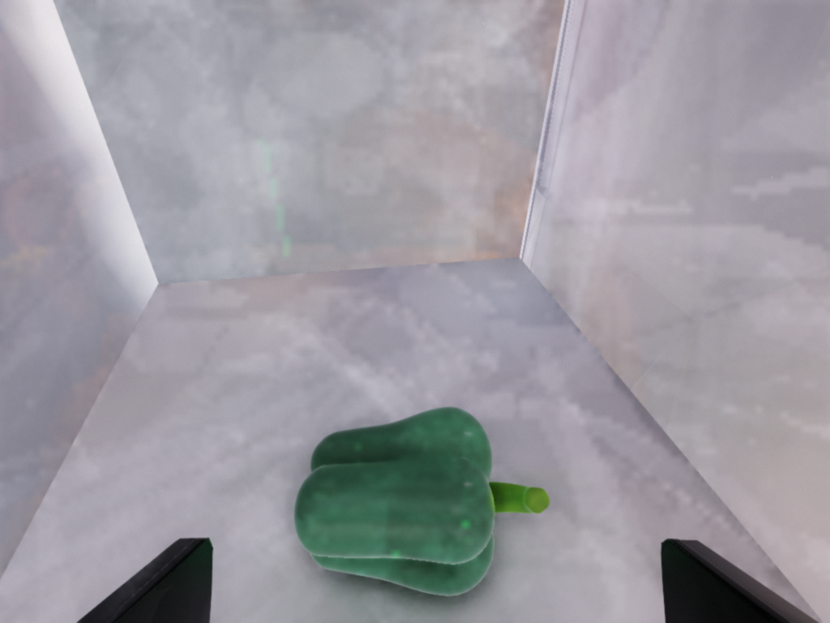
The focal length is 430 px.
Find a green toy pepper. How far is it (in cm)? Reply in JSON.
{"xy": [420, 499], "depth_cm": 10.7}
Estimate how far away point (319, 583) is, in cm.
13.1
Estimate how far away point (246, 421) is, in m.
0.181
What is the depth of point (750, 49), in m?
0.131
